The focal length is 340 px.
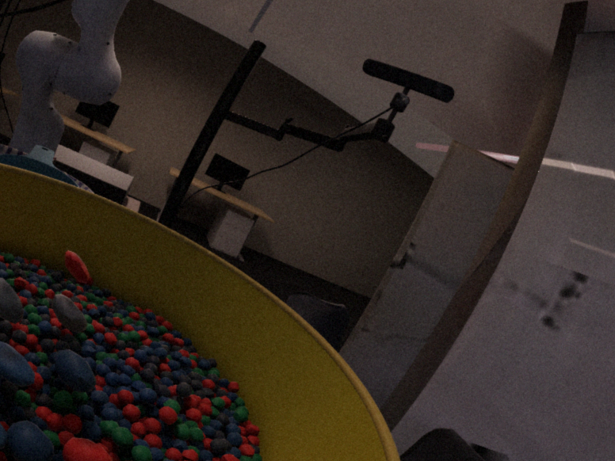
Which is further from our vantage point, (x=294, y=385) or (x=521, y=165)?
(x=521, y=165)

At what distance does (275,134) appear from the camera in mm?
943

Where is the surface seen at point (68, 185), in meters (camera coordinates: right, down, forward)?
(-0.106, -0.020, 0.124)

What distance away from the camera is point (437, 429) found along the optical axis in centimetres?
86.2

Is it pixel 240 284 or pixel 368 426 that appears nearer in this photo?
pixel 368 426

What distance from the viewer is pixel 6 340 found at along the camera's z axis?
6.6 cm

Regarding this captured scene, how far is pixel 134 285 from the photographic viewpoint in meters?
0.139

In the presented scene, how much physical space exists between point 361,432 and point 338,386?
22mm

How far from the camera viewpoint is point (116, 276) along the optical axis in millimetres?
137

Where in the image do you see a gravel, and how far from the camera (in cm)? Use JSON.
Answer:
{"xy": [189, 420], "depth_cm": 9.1}

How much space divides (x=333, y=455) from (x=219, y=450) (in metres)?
0.034

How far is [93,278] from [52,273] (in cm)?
2.1

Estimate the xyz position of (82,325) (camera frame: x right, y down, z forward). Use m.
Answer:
(-0.060, 0.025, 0.074)

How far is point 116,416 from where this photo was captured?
74mm

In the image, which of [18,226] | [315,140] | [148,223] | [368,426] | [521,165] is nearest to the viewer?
[368,426]

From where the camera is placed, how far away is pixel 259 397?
114mm

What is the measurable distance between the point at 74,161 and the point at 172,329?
1.201 m

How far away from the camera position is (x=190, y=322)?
0.139m
